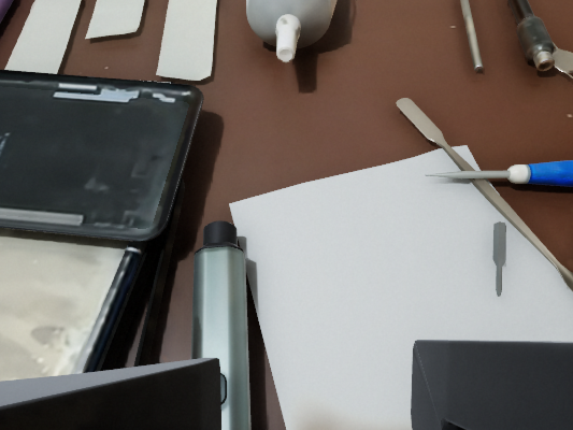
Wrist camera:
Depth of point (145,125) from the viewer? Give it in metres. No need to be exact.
Roughly 0.18 meters
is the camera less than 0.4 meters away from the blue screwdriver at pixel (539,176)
Yes
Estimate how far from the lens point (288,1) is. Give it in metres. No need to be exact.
Roughly 0.20 meters
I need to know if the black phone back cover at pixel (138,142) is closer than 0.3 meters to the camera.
Yes
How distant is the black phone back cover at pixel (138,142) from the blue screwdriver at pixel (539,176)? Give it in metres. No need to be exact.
Roughly 0.15 meters
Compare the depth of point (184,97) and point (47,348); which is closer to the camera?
Point (47,348)
